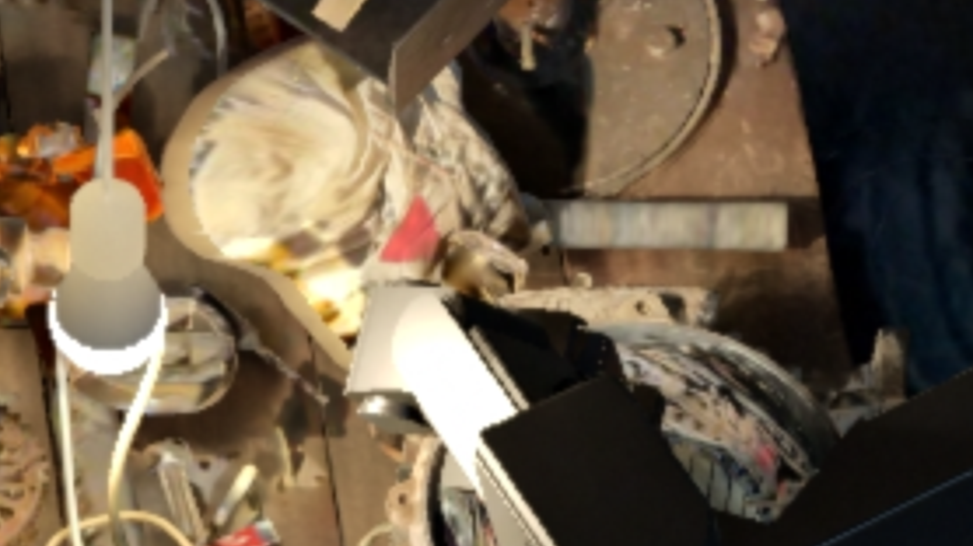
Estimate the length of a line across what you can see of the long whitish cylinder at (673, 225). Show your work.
Real size ≈ 13.6 cm
Opposite edges: (553, 223), (787, 227)
Size in the image = √((787 - 553)² + (227 - 223)²) = 234 px
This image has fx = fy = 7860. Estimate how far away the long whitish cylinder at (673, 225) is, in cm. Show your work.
Depth = focal length × real size / size in the image = 7860 × 13.6 / 234 = 456.8 cm
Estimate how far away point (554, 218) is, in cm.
458.8
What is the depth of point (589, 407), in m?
3.930
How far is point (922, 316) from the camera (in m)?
5.442
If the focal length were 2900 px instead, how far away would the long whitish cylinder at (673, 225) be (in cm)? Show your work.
Depth = focal length × real size / size in the image = 2900 × 13.6 / 234 = 168.5 cm
